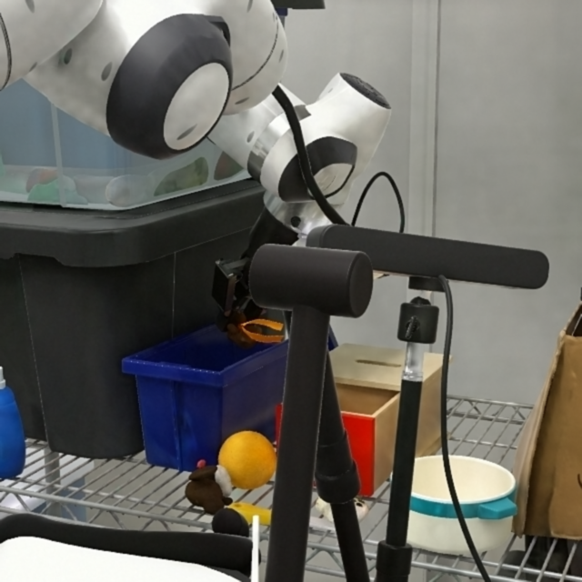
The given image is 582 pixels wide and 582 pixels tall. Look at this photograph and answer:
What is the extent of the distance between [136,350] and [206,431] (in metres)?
0.134

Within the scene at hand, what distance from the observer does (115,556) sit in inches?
24.84

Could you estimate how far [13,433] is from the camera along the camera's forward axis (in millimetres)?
1238

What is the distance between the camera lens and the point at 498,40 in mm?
1951

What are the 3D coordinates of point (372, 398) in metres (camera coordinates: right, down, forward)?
(0.097, 0.128, 1.281)

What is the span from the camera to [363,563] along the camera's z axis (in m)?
0.697

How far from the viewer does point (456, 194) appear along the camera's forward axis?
80.15 inches

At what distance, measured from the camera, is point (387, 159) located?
206.9 centimetres

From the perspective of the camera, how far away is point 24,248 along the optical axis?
1.228m

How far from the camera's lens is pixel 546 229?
1.989 meters

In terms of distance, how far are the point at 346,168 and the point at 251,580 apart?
607mm

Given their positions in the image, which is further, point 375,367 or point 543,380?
point 543,380

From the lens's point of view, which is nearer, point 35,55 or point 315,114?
point 35,55

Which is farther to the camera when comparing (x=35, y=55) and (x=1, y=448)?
(x=1, y=448)

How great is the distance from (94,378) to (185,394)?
0.120m

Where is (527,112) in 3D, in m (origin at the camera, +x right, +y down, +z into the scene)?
(0.430, -0.324, 1.959)

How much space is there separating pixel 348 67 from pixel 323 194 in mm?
1007
